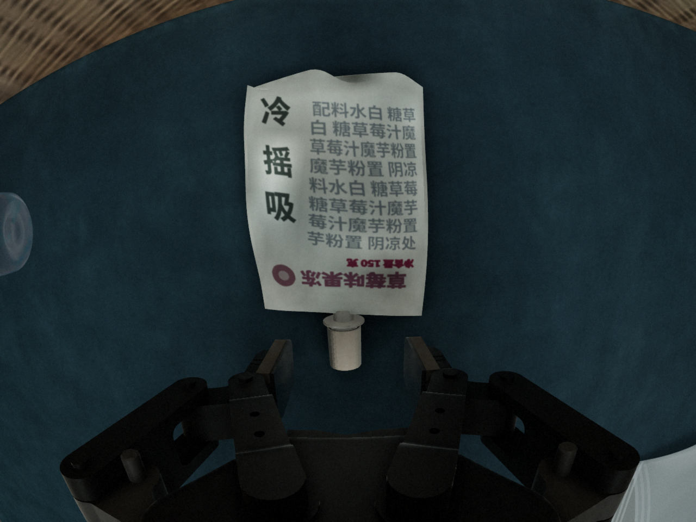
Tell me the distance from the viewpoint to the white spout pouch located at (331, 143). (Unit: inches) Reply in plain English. Somewhere near 5.7 inches.
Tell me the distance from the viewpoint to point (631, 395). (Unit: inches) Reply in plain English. Somewhere near 7.4 inches.
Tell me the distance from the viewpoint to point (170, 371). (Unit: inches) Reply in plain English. Somewhere near 7.3 inches.
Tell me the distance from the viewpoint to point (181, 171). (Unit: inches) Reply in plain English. Somewhere near 6.6 inches.
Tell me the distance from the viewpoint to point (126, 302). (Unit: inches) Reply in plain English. Somewhere near 7.0 inches.
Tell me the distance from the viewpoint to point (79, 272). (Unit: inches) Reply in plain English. Somewhere near 7.0 inches.
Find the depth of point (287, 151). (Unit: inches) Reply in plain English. Depth: 5.8 inches.
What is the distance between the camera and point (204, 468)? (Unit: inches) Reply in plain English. About 7.7 inches from the camera.
